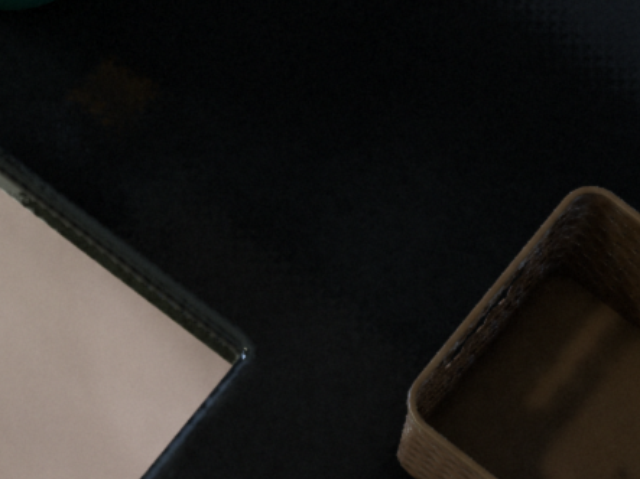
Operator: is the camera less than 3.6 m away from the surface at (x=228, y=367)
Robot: yes
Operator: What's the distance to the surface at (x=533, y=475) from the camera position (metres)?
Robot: 2.08
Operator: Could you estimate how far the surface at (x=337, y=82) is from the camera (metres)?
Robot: 2.16
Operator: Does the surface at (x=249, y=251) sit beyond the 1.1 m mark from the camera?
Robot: yes
